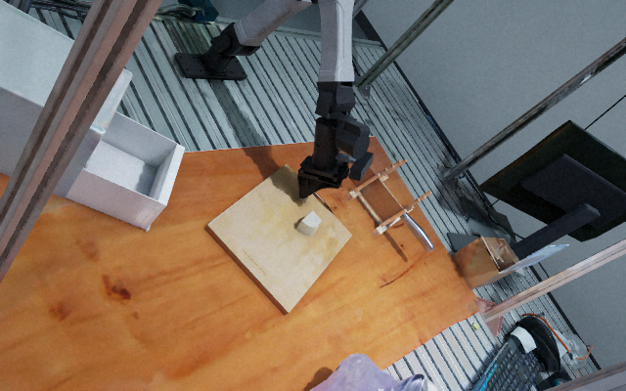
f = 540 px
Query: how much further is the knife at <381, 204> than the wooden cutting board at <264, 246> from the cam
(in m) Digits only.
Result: 0.29
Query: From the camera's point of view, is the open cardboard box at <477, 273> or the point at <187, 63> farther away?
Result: open cardboard box at <477, 273>
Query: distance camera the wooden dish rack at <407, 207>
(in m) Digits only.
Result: 1.41
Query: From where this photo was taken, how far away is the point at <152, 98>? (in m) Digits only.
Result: 1.21
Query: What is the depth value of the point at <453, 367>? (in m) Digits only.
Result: 1.33
